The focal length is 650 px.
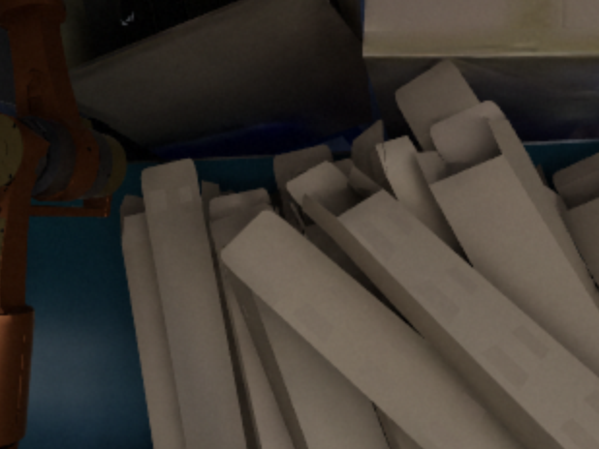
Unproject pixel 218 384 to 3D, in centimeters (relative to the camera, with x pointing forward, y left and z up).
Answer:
(67.8, 8.6, -16.5)

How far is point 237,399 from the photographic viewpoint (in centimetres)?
67.1

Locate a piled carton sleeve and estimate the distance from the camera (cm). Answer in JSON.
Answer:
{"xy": [508, 372], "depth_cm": 51.2}

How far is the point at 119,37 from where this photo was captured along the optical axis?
1.065 m

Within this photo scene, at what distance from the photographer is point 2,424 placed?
43.4cm

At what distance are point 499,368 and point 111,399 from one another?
1.567 ft

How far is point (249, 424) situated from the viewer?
678 mm

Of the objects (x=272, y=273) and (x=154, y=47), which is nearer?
(x=272, y=273)

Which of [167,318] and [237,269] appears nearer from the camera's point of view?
[237,269]

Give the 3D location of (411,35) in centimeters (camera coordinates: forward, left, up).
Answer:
(69.3, -11.3, 19.7)

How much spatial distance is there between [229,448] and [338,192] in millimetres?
281

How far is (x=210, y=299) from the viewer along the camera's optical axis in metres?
0.692

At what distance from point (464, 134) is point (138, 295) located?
38.5 centimetres

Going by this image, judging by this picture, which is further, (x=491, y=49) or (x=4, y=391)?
(x=491, y=49)

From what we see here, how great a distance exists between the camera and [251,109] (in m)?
1.004

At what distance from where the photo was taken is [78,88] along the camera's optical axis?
2.377ft

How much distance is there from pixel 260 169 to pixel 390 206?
0.852ft

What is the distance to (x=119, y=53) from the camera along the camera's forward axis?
2.202 ft
